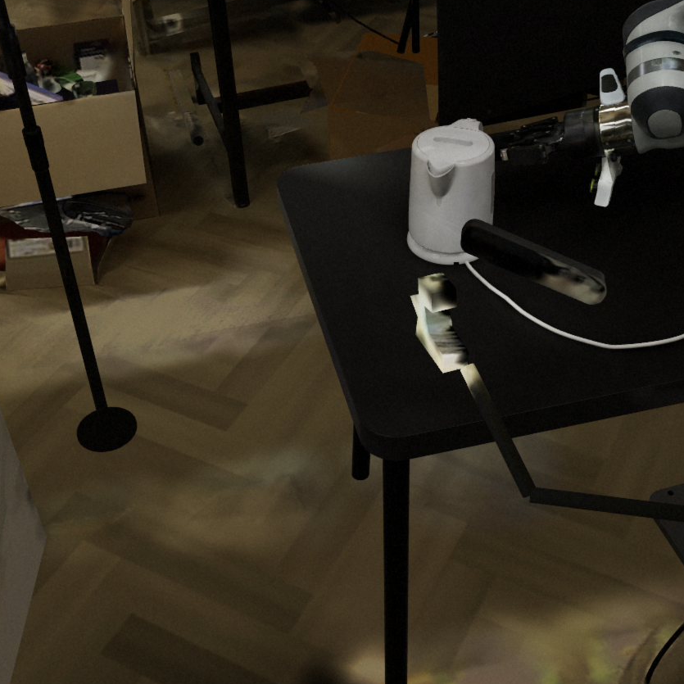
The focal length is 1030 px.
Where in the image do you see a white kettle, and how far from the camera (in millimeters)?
(440,165), 1505 millimeters

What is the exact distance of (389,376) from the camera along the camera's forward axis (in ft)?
4.700

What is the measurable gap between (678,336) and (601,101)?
1.232ft

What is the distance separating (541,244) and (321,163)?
0.448 metres

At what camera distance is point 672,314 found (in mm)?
1505

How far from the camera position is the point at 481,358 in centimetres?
145.2

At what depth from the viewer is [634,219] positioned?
1687 millimetres

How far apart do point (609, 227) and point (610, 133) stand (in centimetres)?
18.8

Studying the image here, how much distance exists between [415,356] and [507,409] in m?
0.159

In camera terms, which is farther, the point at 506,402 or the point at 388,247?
the point at 388,247

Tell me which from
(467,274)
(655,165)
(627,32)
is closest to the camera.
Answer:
(627,32)

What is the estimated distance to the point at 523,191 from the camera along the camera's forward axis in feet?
5.788

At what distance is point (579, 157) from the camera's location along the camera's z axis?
159.1 cm

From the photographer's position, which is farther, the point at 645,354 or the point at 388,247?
the point at 388,247

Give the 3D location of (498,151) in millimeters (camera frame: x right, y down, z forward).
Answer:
(245, -298, 1624)

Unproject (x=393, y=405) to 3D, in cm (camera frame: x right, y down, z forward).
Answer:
(6.9, 8.5, 139.0)

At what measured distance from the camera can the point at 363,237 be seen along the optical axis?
1.685 meters

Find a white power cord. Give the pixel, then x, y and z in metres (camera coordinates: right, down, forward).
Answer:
[519,310], at (0.260, -0.047, 1.518)

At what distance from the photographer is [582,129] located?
61.35 inches
